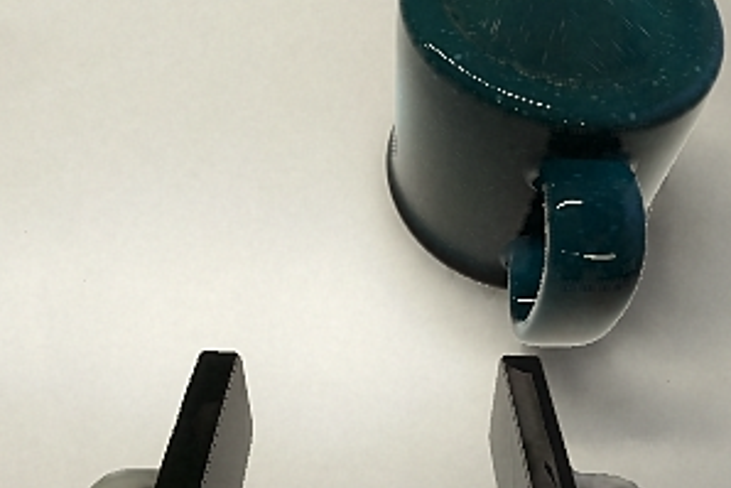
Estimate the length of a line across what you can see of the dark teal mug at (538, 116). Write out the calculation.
Physical size ≈ 8.3 cm
Edge pixels: (395, 61), (669, 167)
Apparent size = √((669 − 395)² + (167 − 61)²) = 294 px
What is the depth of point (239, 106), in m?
0.272
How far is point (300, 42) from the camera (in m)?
0.288
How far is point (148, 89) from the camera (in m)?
0.279
